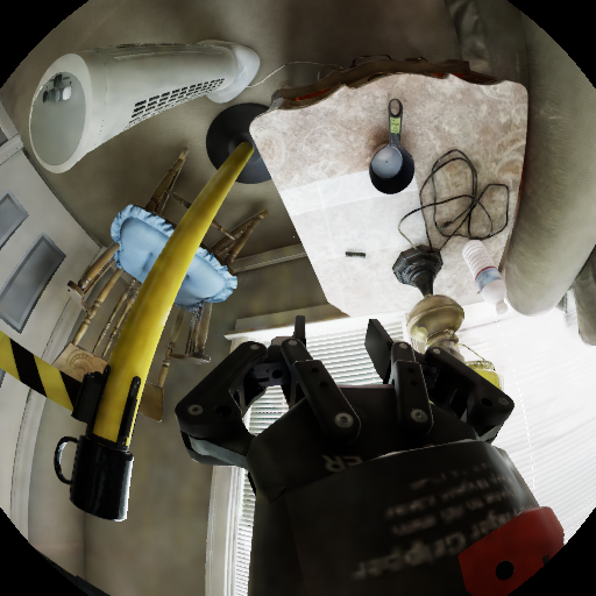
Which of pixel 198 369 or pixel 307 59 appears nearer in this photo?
pixel 307 59

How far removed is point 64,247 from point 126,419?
4.740 feet

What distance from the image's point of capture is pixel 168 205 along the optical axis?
1.08 metres

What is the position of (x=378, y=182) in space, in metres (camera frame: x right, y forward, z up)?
(0.147, 0.408, 0.211)

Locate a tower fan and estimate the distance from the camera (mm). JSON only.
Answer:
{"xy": [130, 80], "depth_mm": 198}

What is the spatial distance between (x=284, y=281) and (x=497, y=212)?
2.954 ft

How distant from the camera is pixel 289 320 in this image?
99.1cm

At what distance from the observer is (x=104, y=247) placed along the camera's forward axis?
129.0 centimetres

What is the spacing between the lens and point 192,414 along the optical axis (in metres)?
0.07

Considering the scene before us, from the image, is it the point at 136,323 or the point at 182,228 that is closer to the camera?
the point at 136,323

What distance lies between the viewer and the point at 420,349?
0.74 m

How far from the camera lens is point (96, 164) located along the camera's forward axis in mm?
838

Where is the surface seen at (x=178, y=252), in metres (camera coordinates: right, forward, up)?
(-0.213, 0.407, 0.082)

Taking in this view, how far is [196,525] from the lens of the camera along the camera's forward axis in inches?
22.84

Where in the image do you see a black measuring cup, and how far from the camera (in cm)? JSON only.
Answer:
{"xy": [389, 167], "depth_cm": 39.2}

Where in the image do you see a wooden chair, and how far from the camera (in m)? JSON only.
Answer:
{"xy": [73, 357], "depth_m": 0.680}

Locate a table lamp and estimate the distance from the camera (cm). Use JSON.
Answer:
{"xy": [439, 312], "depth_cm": 43.2}

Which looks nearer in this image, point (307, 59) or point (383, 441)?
point (383, 441)

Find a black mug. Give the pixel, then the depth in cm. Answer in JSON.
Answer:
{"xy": [93, 481], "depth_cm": 16.3}

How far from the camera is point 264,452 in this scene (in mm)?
62

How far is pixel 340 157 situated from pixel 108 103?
378 millimetres

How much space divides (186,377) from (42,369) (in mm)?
834

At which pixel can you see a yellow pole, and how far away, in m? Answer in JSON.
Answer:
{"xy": [148, 314], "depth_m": 0.323}
